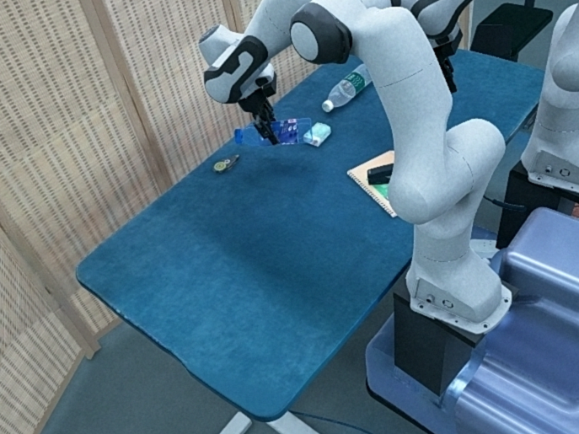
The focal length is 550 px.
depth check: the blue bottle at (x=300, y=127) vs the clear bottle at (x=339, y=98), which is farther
clear bottle

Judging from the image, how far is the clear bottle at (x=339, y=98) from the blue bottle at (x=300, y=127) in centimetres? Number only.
30

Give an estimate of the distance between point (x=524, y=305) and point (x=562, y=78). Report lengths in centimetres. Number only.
50

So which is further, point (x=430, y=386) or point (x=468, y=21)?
point (x=468, y=21)

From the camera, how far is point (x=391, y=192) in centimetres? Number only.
96

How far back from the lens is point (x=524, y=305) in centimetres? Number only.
127

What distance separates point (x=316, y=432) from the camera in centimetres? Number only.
174

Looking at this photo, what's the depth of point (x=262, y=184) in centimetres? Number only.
157

